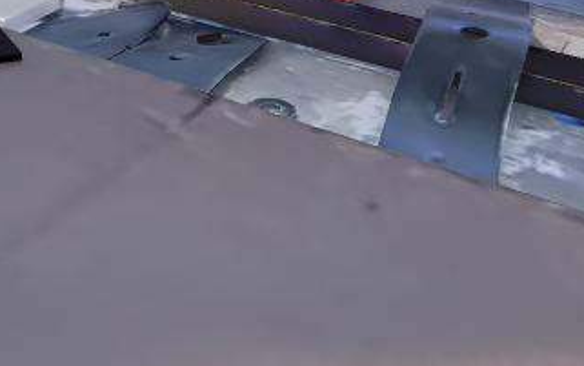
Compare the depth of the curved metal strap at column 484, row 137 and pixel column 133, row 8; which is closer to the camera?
the curved metal strap at column 484, row 137
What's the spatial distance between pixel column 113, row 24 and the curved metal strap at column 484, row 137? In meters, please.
about 0.301 m
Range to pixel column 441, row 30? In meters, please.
about 0.760 m
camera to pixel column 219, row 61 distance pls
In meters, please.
about 0.738 m
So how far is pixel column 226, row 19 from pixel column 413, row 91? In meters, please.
about 0.193 m
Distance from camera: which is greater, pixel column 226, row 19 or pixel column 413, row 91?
pixel column 226, row 19
